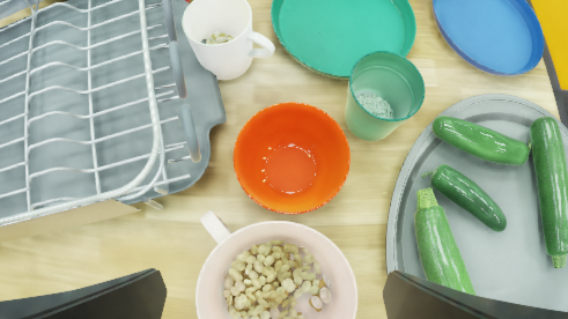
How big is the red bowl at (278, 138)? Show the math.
Actual size ≈ 11.1 cm
Edges: (232, 157), (350, 157)
Apparent size = 350 - 232 = 118 px
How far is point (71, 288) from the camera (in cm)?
33.9
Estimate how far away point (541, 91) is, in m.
0.430
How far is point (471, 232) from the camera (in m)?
0.363
